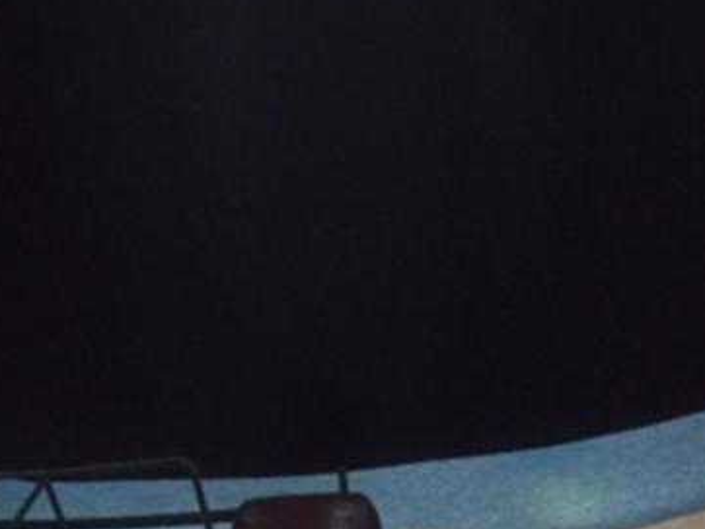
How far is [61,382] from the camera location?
3.759 feet

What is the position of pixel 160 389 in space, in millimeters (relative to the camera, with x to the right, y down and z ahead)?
(-387, 250, 1147)

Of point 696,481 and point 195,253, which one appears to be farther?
point 696,481

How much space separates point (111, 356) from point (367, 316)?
1.708 feet

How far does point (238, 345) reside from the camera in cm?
111.9

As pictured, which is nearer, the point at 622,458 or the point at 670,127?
the point at 670,127

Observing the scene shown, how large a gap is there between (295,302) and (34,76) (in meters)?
0.675

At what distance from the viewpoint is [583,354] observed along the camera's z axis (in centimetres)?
114.5

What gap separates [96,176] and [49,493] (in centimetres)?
97.5

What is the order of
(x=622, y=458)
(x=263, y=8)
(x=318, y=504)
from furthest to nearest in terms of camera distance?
(x=622, y=458) > (x=263, y=8) > (x=318, y=504)

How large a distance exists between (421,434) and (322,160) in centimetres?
57.7

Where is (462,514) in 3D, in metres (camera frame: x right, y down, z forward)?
(0.250, 0.553, 1.239)

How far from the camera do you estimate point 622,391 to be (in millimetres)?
1173

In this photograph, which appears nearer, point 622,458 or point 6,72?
point 6,72

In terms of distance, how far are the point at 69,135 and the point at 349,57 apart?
0.538 metres

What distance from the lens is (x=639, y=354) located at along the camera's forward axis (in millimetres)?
1156

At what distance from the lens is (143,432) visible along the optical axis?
3.854 ft

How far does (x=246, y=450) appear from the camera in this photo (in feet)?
3.876

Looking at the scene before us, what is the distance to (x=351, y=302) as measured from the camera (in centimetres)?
109.5

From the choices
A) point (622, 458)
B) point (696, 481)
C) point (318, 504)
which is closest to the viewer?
point (318, 504)

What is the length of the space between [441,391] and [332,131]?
541 mm

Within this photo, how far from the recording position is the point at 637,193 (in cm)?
107.9

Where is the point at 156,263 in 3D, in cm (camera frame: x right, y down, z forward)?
(-36.7, -0.5, 108.6)
